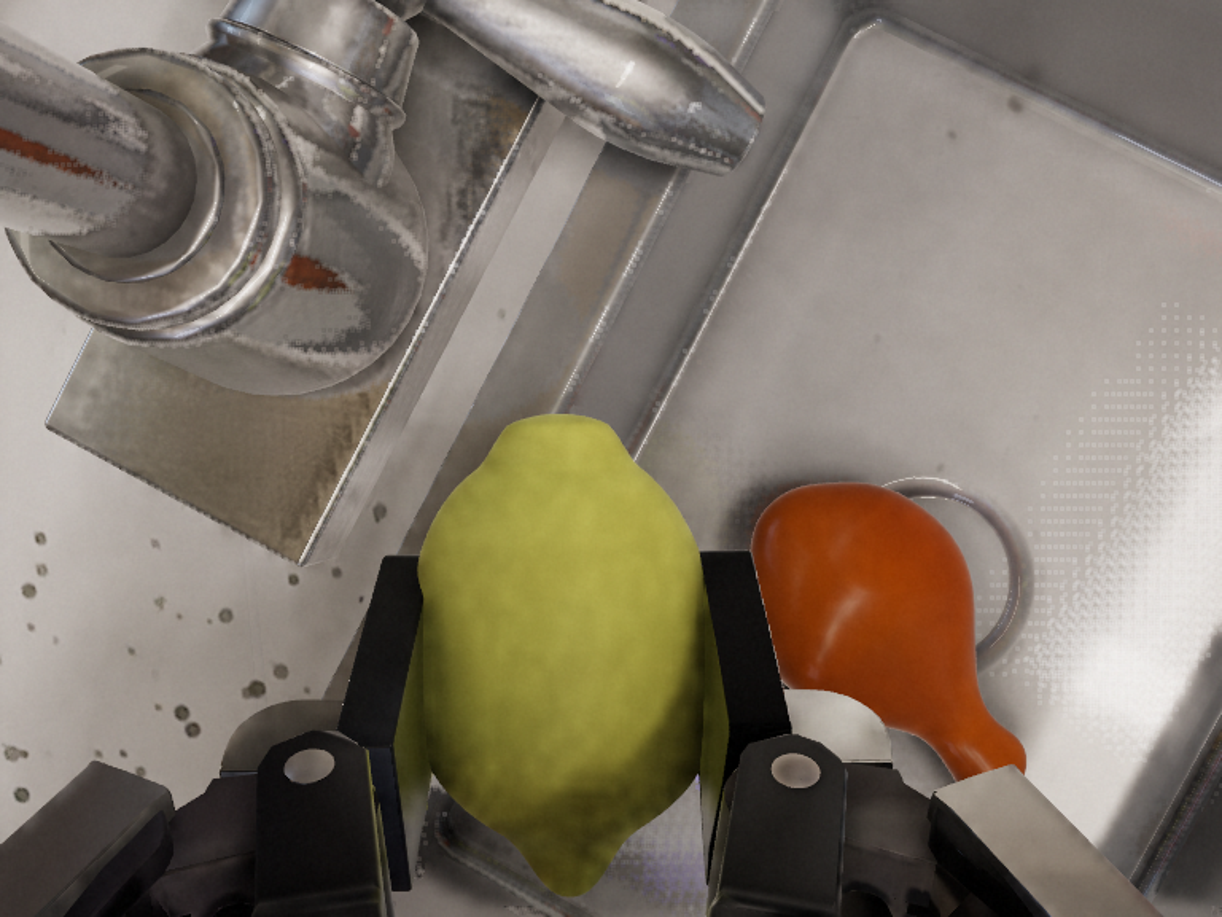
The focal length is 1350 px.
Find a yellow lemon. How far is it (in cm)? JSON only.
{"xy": [586, 572], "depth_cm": 15.1}
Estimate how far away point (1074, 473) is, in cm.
29.1
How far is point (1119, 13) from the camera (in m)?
0.246
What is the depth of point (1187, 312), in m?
0.288
